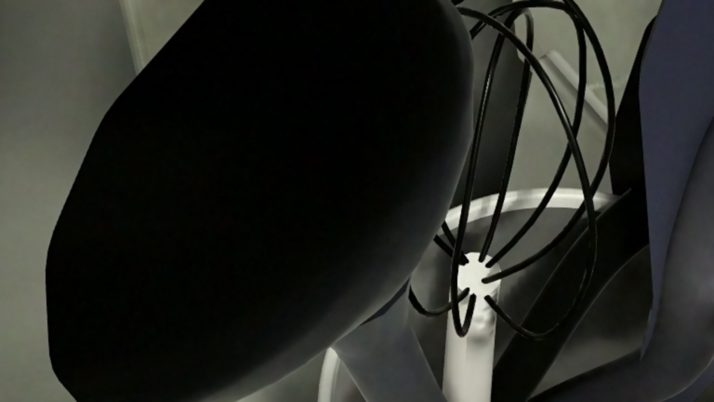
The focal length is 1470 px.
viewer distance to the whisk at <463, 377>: 14.5 in.
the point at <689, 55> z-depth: 10.8 in.
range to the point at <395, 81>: 9.2 in.
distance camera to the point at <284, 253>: 8.8 in.
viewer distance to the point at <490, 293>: 13.7 in.
